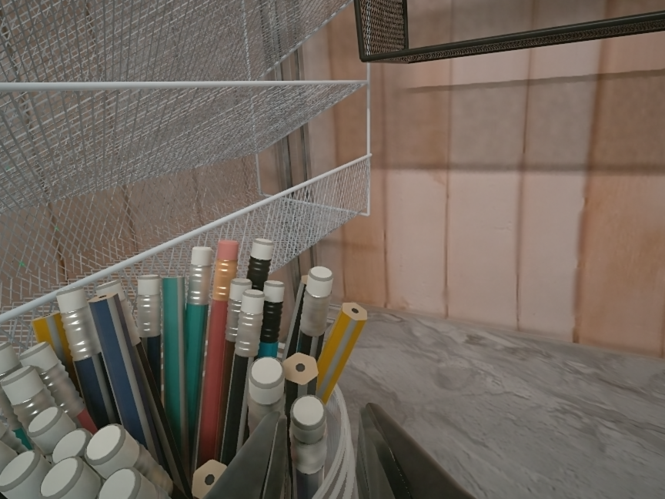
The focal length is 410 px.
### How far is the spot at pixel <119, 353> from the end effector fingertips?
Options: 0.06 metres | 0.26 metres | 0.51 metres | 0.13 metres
0.06 metres

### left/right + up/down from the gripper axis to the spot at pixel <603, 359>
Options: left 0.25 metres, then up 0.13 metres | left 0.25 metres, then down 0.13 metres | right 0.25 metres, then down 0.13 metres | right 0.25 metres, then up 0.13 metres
right 0.25 metres, then down 0.13 metres

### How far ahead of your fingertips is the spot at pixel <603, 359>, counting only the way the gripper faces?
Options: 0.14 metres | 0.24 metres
0.24 metres

